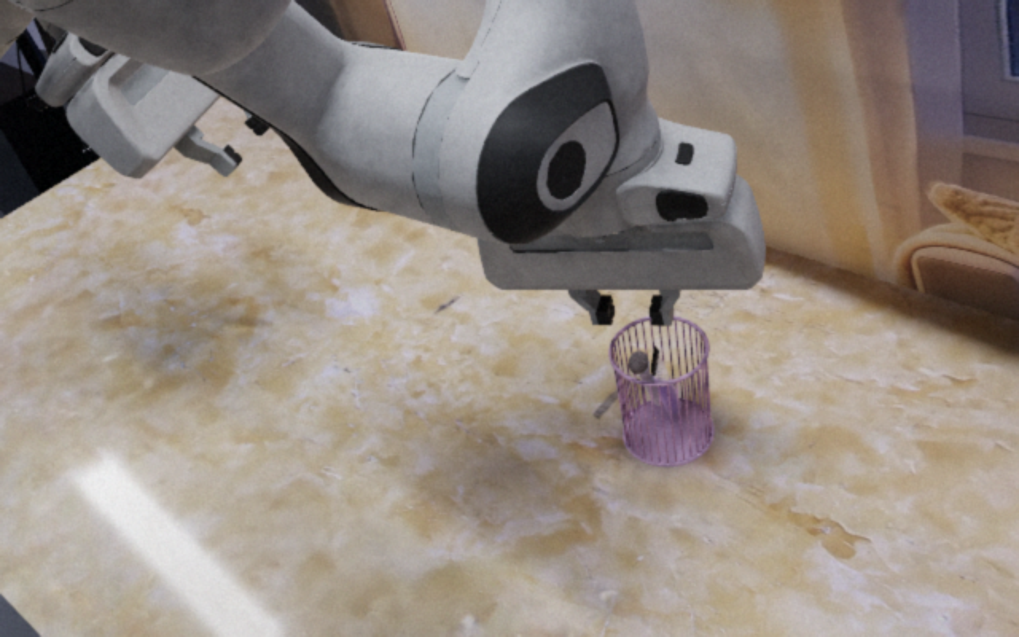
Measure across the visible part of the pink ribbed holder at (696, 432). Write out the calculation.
Actual size: about 7.3 cm
Edge pixels: (617, 394), (709, 388)
Size in the image = sqrt((709 - 617)^2 + (394 - 388)^2) = 92 px
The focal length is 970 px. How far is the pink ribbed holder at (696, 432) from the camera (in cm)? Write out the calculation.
Distance from the camera = focal length * actual size / size in the image = 970 * 7.3 / 92 = 77.0 cm
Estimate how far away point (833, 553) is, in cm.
71.0
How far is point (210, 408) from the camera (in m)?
0.957
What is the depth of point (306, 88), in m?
0.522
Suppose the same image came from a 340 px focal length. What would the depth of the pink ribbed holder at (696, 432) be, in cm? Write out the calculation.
Distance from the camera = focal length * actual size / size in the image = 340 * 7.3 / 92 = 27.0 cm
